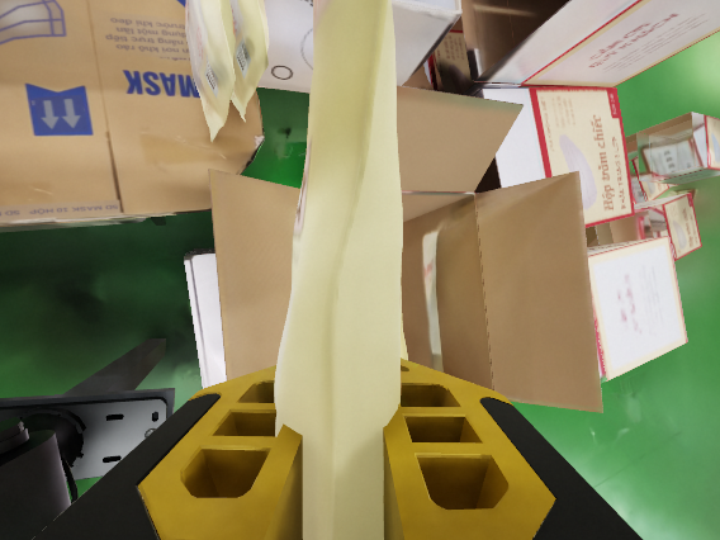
For alignment with the yellow plastic bag at <211, 32>, is a left correction of the hand required?
yes
To aim at the yellow plastic bag at <211, 32>, must I shift up or down in what my camera sees? Tell me briefly.
Up, in the camera frame.
The yellow plastic bag at <211, 32> is how far from the camera in m? Tell me briefly.
Close to 0.266 metres.
